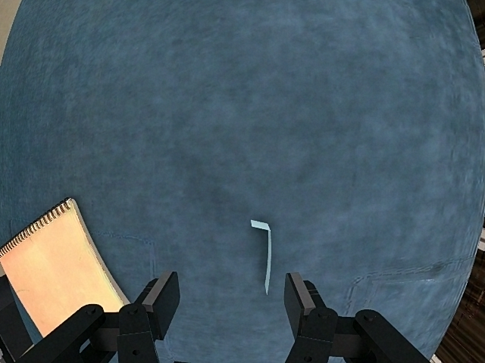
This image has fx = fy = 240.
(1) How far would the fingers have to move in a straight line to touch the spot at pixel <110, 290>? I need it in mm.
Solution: 157
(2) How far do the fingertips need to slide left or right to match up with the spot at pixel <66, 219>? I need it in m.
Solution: 0.174 to the left
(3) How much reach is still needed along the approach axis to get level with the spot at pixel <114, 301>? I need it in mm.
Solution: 68
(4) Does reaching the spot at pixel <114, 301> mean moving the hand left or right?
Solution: left
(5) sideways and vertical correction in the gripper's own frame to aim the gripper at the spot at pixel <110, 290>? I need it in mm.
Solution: 129 to the left; 58 down
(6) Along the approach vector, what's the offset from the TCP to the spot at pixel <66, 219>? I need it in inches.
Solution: 2.8
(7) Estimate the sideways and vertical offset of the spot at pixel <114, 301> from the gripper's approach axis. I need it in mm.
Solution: 127 to the left; 72 down
